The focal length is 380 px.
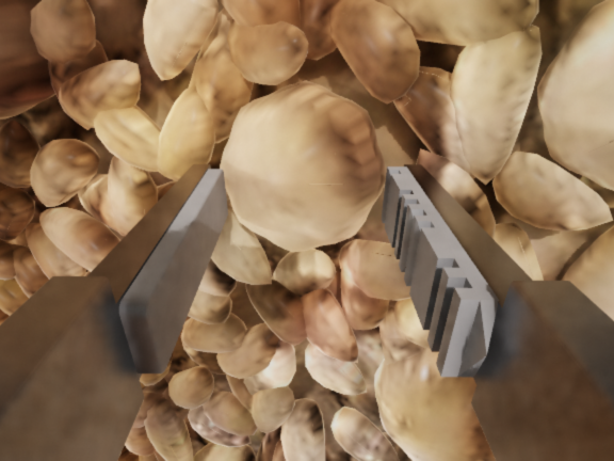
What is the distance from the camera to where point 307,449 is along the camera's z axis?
4.53 inches

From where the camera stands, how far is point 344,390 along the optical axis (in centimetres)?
11.3

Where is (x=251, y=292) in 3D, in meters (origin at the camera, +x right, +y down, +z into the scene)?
(-0.015, 0.017, 0.101)

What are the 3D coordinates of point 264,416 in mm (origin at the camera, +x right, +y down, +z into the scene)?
(-13, 56, 113)

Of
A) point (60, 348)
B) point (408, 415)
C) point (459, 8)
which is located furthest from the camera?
point (408, 415)

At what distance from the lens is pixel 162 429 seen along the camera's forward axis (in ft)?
0.414

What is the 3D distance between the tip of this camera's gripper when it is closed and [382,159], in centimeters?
1.8

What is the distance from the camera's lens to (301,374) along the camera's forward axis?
0.411 ft

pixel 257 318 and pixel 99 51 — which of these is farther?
pixel 257 318

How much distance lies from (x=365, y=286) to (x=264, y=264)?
0.082 feet

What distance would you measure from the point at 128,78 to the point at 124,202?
29 mm

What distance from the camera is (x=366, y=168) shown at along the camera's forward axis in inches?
3.03

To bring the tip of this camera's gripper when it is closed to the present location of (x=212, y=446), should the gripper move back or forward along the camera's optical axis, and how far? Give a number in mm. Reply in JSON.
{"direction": "forward", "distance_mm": 55}

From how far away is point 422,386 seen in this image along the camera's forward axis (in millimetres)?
95

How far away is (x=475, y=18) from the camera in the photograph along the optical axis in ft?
0.212

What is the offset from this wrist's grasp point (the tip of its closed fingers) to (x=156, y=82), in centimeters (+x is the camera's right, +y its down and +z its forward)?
(-3.8, -2.9, 1.3)

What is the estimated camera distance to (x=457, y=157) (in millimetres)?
81

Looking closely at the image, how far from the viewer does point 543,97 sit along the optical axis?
0.078m

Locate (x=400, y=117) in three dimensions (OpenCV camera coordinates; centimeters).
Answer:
(2.2, -2.6, 8.9)

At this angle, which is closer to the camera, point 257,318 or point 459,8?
point 459,8

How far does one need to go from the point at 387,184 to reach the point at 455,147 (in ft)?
0.054

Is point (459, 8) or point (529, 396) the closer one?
point (529, 396)

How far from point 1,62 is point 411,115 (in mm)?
87

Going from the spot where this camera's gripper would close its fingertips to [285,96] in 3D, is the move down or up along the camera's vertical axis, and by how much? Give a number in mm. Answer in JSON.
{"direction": "up", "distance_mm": 19}

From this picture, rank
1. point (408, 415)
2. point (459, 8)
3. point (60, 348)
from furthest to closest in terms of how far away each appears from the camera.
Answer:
point (408, 415) > point (459, 8) > point (60, 348)

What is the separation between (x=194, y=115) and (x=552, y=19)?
7.6cm
